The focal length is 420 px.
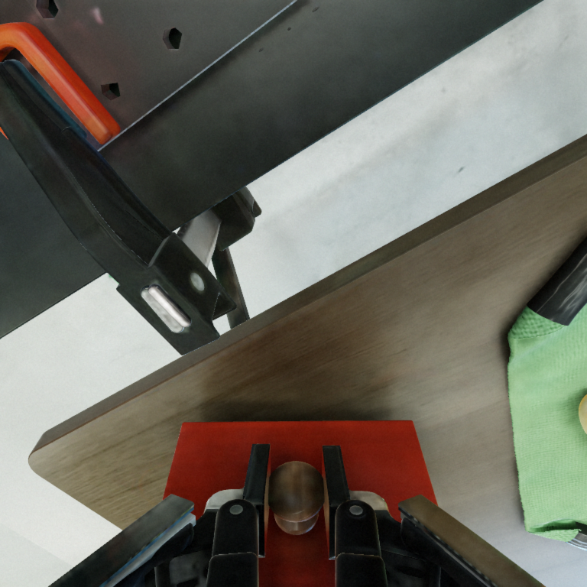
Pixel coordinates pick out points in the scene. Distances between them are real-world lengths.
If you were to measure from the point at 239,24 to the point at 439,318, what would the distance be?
0.469ft

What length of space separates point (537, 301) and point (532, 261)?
0.019 metres

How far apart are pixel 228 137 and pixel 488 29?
3.55 inches

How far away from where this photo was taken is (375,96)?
14.3 centimetres

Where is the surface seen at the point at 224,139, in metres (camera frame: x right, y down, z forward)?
(-0.025, -0.055, 0.151)

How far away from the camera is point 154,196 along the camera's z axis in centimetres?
16.2

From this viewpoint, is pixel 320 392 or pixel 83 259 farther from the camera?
pixel 320 392

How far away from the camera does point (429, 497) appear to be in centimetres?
17.7

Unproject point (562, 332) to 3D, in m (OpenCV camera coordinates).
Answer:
(0.125, 0.018, 0.197)

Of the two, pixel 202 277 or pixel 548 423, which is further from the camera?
pixel 548 423

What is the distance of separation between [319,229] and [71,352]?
0.733 metres

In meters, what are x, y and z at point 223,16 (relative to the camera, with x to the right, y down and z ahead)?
(-0.020, -0.080, 0.122)

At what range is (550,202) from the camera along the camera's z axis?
0.549ft

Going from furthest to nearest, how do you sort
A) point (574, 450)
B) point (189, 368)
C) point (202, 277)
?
point (574, 450) > point (189, 368) > point (202, 277)

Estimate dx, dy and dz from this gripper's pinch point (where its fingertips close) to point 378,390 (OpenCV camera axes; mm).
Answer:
(43, -20, 46)

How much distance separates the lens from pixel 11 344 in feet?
3.646

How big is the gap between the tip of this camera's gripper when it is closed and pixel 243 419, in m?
0.065

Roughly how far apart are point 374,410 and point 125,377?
1.076 metres

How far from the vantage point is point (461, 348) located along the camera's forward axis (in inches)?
8.11

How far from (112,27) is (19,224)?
0.087m

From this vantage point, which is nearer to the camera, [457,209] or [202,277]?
[202,277]

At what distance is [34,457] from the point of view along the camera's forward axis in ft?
0.821

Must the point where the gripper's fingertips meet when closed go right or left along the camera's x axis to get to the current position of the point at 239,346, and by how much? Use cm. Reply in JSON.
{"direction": "left", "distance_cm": 2.7}

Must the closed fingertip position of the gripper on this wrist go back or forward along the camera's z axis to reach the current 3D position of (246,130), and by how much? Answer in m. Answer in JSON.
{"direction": "back", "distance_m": 0.025}

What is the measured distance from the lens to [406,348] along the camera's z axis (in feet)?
0.676

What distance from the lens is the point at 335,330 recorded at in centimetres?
20.1

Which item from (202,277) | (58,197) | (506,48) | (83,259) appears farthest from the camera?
(506,48)
